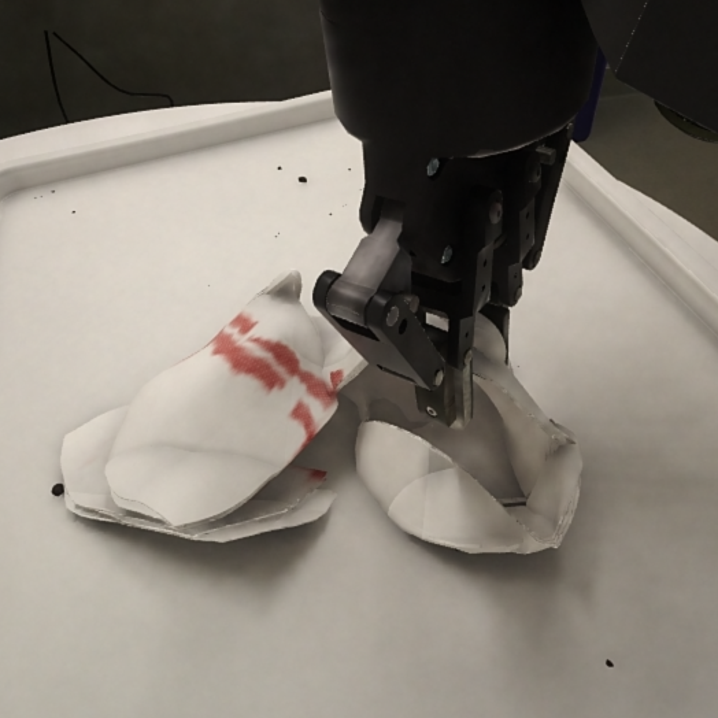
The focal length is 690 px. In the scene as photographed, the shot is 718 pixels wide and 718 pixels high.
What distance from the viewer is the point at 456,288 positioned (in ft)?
0.743

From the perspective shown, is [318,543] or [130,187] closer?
[318,543]

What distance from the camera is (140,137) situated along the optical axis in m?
0.575

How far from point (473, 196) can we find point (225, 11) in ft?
6.538

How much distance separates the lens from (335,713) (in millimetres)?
256

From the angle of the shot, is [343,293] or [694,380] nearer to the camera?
[343,293]

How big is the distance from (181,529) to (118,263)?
0.261 meters

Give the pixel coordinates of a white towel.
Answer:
[211, 470]

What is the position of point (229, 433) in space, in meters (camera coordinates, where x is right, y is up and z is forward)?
(-0.058, -0.033, 0.308)

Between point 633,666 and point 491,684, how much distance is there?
52mm

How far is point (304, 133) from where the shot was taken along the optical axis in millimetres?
594

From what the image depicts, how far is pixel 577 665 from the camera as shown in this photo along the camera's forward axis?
25.7 centimetres

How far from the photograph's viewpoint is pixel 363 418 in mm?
351

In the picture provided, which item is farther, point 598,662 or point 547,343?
point 547,343

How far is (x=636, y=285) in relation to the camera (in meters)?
0.401

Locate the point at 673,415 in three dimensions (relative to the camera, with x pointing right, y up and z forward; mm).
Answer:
(151, -27, 331)

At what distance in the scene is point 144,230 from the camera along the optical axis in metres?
0.511

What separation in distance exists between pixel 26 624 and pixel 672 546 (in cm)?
27.3
